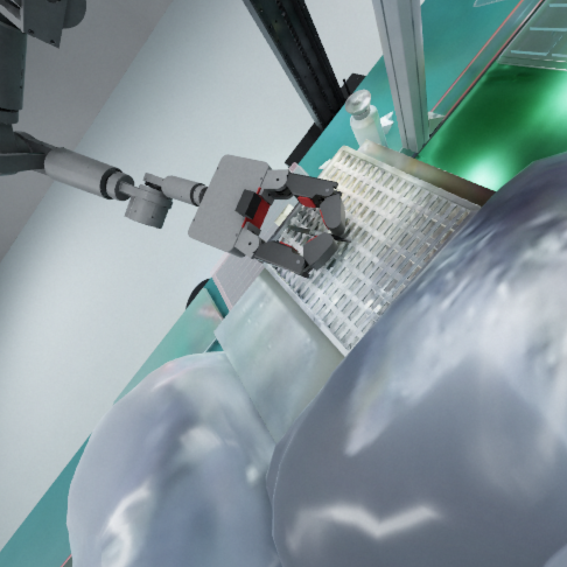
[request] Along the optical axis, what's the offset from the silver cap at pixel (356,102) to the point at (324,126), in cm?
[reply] 51.8 centimetres
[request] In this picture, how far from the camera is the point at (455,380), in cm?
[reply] 19.7 centimetres
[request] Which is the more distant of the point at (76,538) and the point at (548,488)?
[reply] The point at (76,538)
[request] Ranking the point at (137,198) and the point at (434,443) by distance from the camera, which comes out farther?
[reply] The point at (137,198)
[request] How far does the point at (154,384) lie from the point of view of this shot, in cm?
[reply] 51.8 centimetres
